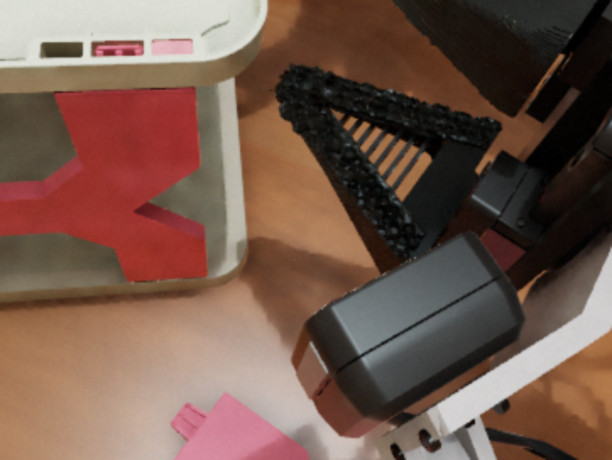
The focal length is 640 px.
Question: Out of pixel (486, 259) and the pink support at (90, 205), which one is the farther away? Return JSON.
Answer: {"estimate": "pink support at (90, 205)"}

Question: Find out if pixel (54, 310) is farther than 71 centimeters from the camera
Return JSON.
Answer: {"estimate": false}

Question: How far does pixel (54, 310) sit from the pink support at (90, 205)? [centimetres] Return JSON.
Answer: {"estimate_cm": 11.1}

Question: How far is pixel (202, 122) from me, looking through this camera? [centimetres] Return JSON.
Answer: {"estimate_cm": 37.7}

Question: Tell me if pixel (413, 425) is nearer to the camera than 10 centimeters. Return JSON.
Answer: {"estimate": false}

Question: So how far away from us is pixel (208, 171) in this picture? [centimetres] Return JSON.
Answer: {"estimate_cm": 36.4}

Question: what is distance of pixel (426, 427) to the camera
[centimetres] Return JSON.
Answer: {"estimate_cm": 12.1}

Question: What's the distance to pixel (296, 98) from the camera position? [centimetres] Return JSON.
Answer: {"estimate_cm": 22.5}

